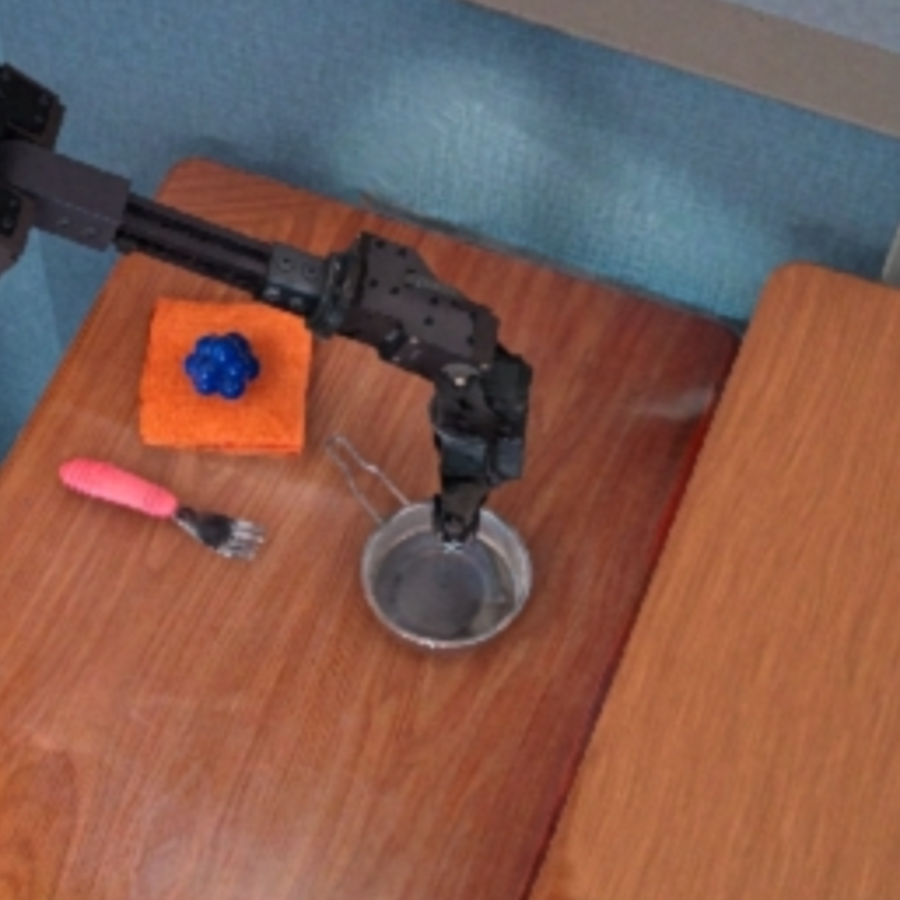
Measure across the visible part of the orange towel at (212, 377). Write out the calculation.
True span ≈ 10.4 cm
Endpoints: (144, 372), (307, 384)
Span in pixels = √((307 - 144)² + (384 - 372)²) = 163 px
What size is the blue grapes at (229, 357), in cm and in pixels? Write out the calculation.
True span ≈ 4.6 cm
Endpoints: (196, 391), (248, 339)
Span in pixels = √((248 - 196)² + (391 - 339)²) = 74 px
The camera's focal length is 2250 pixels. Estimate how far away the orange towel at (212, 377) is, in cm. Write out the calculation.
Depth = focal length × true span / span in pixels = 2250 × 10.4 / 163 = 143.6 cm
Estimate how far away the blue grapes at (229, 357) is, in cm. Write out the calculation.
Depth = focal length × true span / span in pixels = 2250 × 4.6 / 74 = 139.9 cm
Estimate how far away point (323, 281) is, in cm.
117.1
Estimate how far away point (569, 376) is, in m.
1.420
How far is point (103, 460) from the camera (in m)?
1.409
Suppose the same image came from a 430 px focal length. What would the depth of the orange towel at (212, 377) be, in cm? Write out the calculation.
Depth = focal length × true span / span in pixels = 430 × 10.4 / 163 = 27.4 cm
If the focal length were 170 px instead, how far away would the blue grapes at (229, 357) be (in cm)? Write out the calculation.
Depth = focal length × true span / span in pixels = 170 × 4.6 / 74 = 10.6 cm
